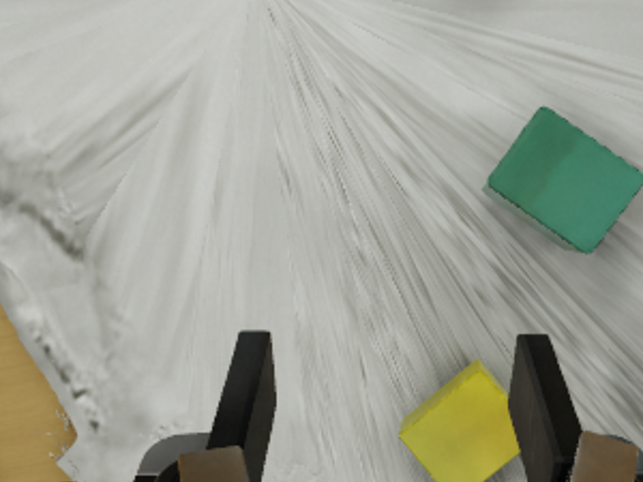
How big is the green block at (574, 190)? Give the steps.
Real size ≈ 3.7 cm
Edge pixels: (510, 145), (616, 220)
Size in the image = √((616 − 510)² + (220 − 145)²) = 130 px
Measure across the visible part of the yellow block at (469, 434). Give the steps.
Real size ≈ 3.2 cm
Edge pixels: (435, 392), (497, 469)
Size in the image = √((497 − 435)² + (469 − 392)²) = 99 px
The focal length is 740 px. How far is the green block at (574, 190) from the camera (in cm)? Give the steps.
Distance = focal length × real size / size in the image = 740 × 3.7 / 130 = 21.1 cm
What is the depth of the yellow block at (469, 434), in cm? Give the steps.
Distance = focal length × real size / size in the image = 740 × 3.2 / 99 = 23.9 cm
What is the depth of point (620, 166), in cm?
21.3
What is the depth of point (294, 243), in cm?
26.6
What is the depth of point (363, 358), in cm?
26.5
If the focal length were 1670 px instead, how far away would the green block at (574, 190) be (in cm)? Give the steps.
Distance = focal length × real size / size in the image = 1670 × 3.7 / 130 = 47.5 cm
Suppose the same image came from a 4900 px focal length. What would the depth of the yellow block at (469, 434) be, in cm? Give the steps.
Distance = focal length × real size / size in the image = 4900 × 3.2 / 99 = 158.4 cm
